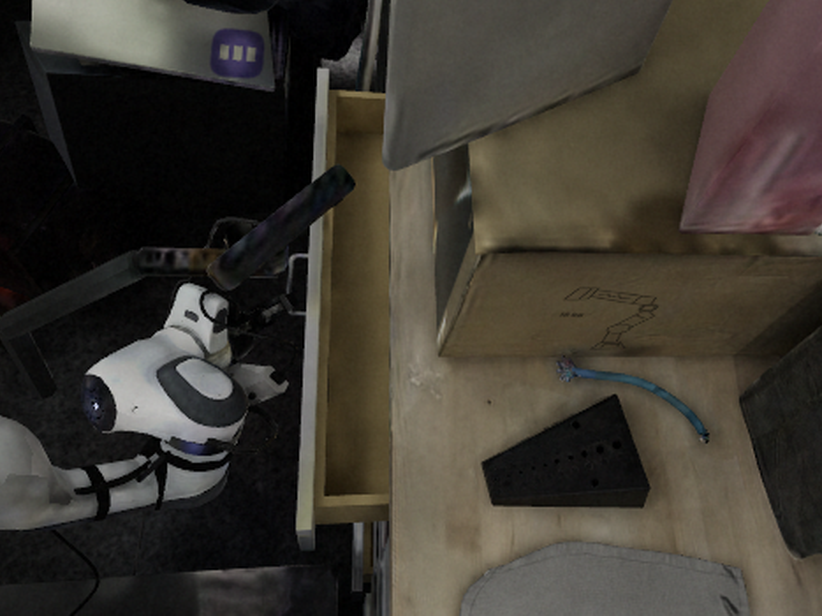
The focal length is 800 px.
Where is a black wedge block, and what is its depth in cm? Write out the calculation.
Pixel: (599, 437)
Endpoints: (491, 499), (637, 447)
Span in pixels = sqrt((637 - 491)**2 + (499 - 447)**2) = 155 px
Actual span ~ 19.7 cm
Distance = focal length * actual span / span in pixels = 800 * 19.7 / 155 = 101.7 cm
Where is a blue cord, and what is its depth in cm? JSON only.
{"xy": [572, 372], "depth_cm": 109.5}
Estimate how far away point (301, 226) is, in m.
0.802
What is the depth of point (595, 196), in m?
0.851
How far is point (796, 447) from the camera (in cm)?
100.9
